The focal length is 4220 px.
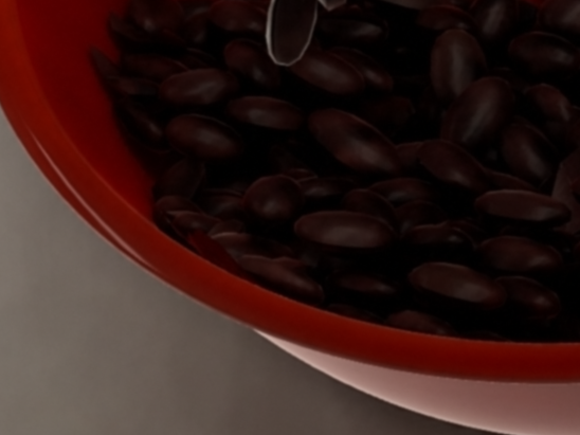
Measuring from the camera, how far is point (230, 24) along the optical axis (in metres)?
0.561

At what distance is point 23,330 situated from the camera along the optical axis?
57.4 centimetres

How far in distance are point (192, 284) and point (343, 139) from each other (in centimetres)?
5.2

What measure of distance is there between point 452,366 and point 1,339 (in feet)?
0.348

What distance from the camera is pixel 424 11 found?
22.39 inches

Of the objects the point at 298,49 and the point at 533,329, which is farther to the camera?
the point at 533,329

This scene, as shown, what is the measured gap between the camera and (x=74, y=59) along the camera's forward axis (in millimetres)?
548

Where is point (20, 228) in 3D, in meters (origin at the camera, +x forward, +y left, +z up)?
(0.586, 0.037, -0.001)

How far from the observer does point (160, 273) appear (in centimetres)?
50.1

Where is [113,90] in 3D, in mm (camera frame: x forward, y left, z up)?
(555, 23, 17)

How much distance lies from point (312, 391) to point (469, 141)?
0.132 feet

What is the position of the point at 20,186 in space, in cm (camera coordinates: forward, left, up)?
(59.1, 3.8, 0.4)

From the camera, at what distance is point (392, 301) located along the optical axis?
51.2cm

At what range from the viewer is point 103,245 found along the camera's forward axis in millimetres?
581

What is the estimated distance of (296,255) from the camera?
20.95 inches

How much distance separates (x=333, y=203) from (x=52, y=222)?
6.6cm

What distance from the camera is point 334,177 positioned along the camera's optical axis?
536 mm

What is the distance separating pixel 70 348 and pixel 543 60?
0.246 ft

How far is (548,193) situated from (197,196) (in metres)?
0.045
